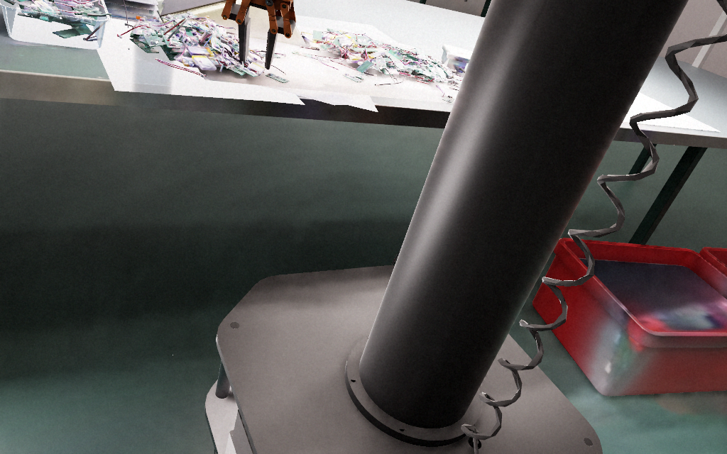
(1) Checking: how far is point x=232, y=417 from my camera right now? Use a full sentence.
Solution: From where the picture was taken, point x=232, y=417 is about 2.6 feet away.
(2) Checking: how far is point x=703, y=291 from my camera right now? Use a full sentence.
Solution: From where the picture was taken, point x=703, y=291 is about 5.4 feet away.
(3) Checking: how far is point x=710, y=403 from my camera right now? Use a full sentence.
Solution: From where the picture was taken, point x=710, y=403 is about 5.0 feet away.
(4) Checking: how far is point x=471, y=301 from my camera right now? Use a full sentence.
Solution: From where the picture was taken, point x=471, y=301 is about 1.8 feet away.
